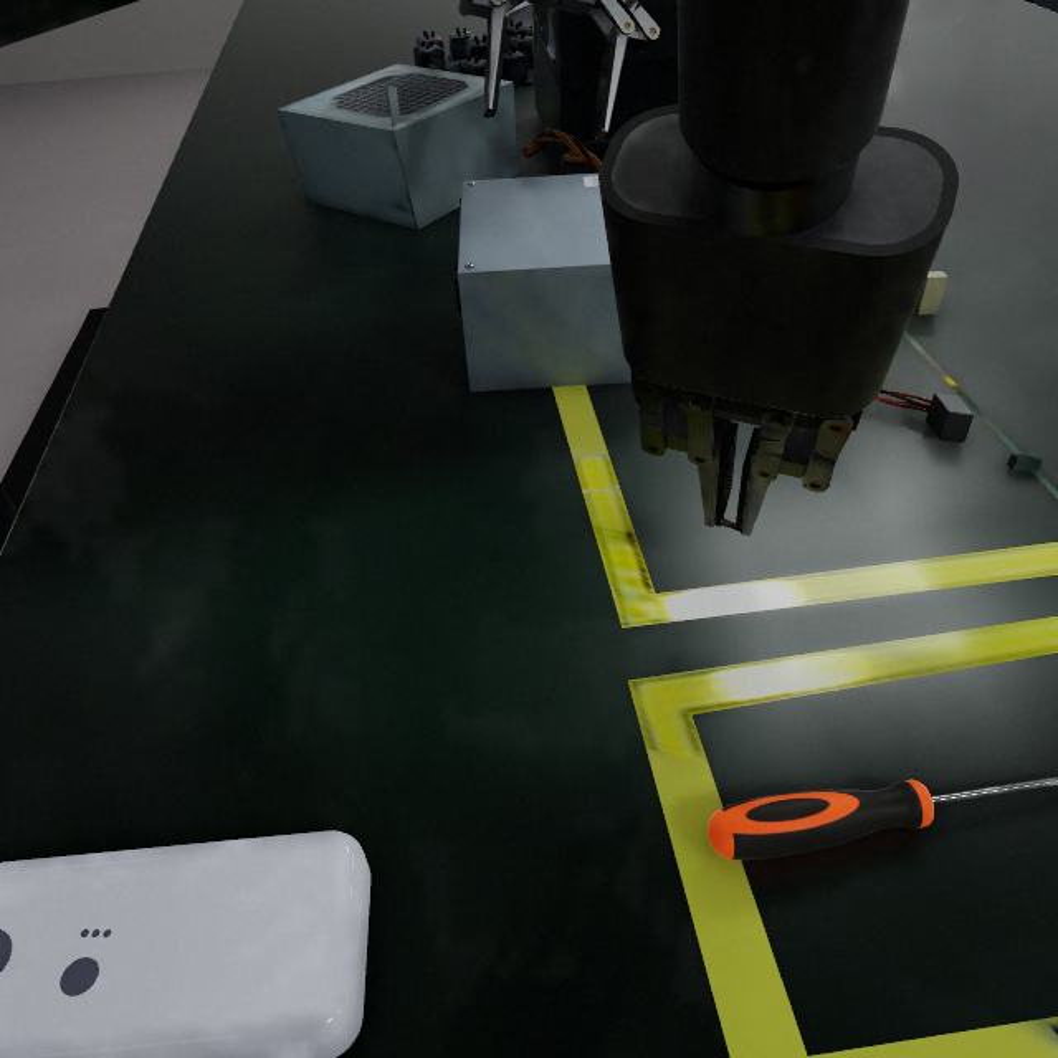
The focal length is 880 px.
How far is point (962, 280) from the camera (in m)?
0.68
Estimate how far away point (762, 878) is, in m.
0.34
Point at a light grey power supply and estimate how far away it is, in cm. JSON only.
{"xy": [377, 123], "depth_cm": 75.8}
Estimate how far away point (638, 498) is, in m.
0.51
